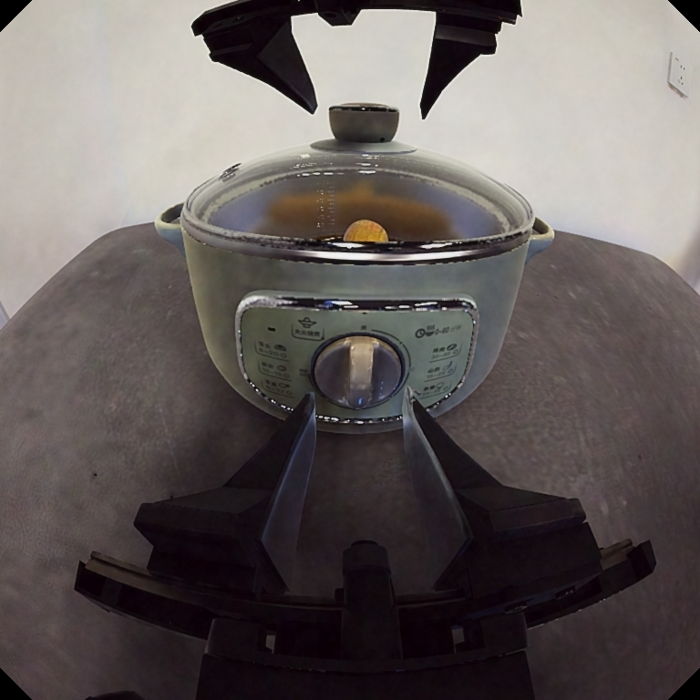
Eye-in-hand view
In this image, the depth of the green electric pot @ <406, 303> is roughly 12.5 centimeters.
The camera sees the clear glass lid @ <300, 208> at a depth of 12.9 centimeters.
A straight line from the green electric pot @ <406, 303> to the surface at <542, 359> would be 22.2 centimeters long.
The surface at <451, 456> sits 9.2 centimeters from the camera.
The z-distance from the camera to the surface at <373, 429> is 18.5 centimeters.
